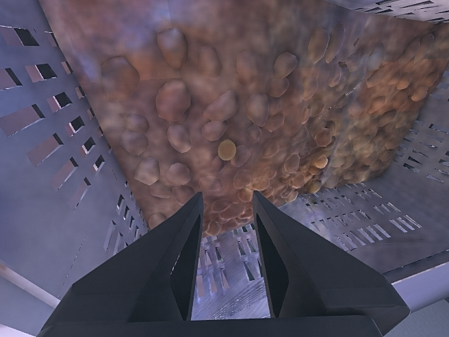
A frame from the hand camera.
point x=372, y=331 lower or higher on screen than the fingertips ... lower
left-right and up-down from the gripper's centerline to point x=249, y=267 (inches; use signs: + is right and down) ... (1, 7)
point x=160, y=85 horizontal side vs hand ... left
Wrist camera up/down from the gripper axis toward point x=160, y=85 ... up
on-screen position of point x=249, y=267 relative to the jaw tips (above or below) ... below
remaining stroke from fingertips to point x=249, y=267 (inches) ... 2
